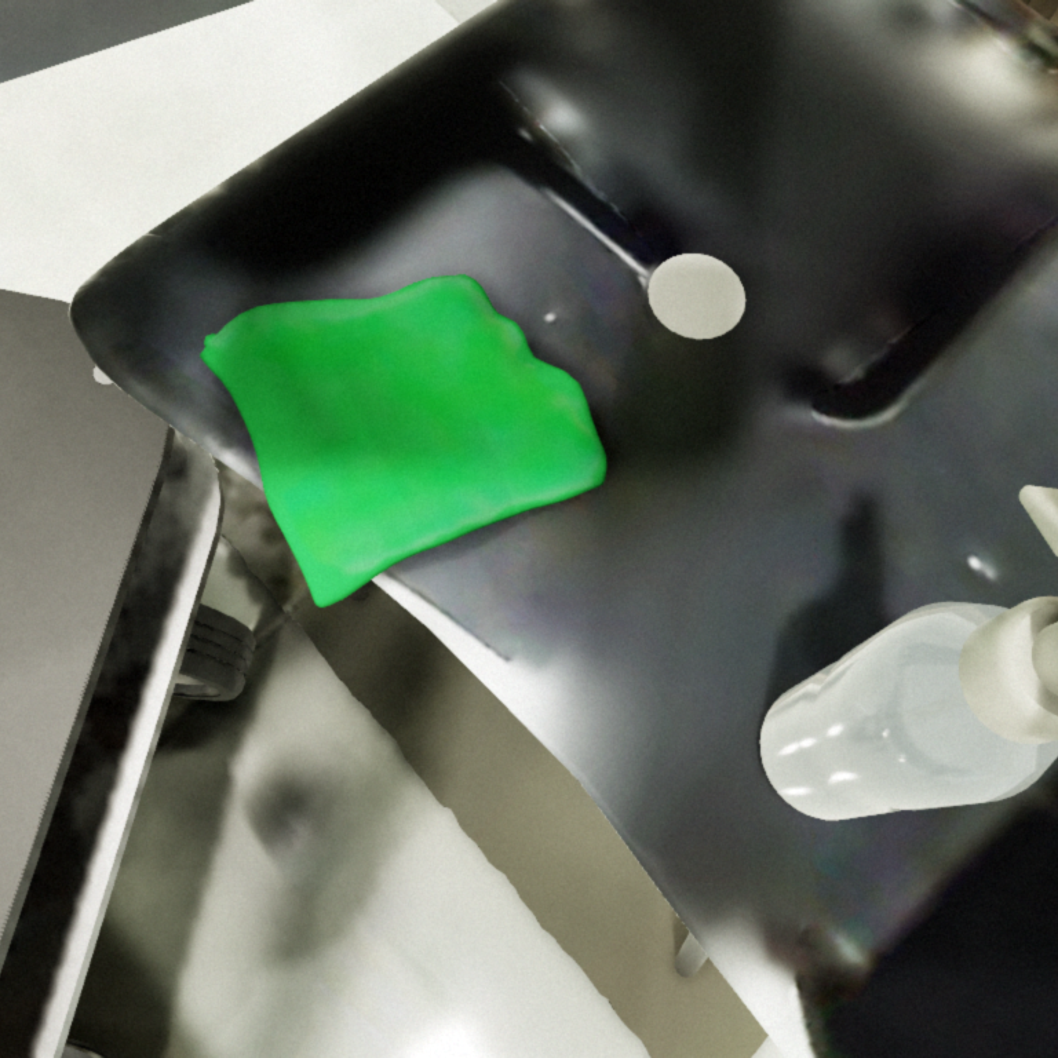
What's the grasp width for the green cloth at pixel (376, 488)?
To fit around the green cloth at pixel (376, 488), the fingers should spread 10.8 centimetres.
